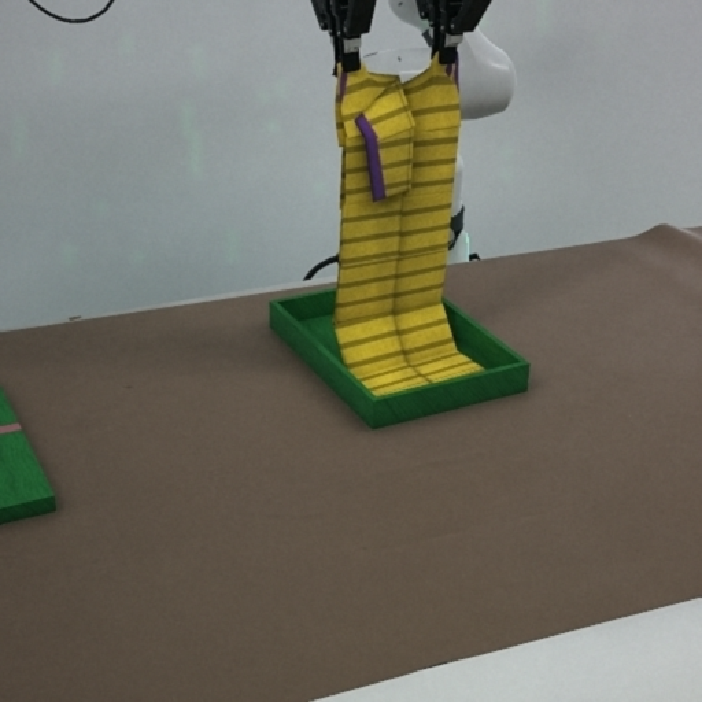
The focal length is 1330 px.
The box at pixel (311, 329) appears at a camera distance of 1.77 metres.
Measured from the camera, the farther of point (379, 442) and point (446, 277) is point (446, 277).
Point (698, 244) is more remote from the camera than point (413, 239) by 0.40 metres.
